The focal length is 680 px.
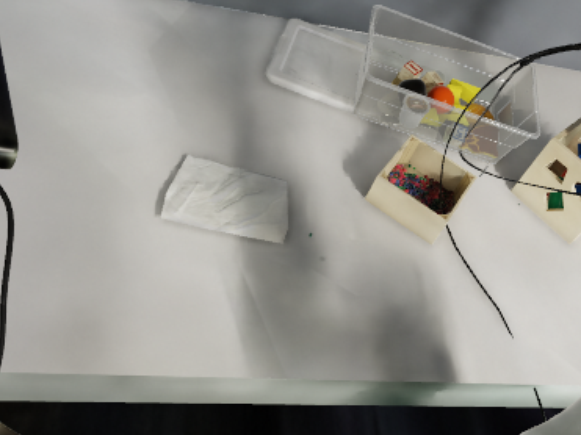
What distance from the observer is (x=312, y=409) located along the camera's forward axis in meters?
2.023

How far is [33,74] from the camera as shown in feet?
3.618

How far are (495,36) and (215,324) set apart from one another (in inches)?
35.79

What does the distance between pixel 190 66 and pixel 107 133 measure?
0.221 meters

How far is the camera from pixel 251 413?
1970mm

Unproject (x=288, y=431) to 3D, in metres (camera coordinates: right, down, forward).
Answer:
(-0.004, 0.611, 1.966)

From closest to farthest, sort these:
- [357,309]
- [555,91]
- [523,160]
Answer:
[357,309]
[523,160]
[555,91]

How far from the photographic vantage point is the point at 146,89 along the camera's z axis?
1.145 m

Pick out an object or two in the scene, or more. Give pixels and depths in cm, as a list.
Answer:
- wooden box [429,160]: 116.0 cm
- white packet [213,202]: 103.0 cm

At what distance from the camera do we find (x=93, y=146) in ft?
3.432

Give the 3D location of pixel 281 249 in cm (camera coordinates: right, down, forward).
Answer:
(-1.4, 4.8, 101.8)

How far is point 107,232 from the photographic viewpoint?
3.157ft

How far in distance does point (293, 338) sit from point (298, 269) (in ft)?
0.370

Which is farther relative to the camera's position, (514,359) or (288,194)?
(288,194)

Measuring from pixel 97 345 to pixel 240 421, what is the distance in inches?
46.00

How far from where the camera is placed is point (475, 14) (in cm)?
137.9

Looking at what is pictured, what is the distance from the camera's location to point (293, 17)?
135.8 centimetres
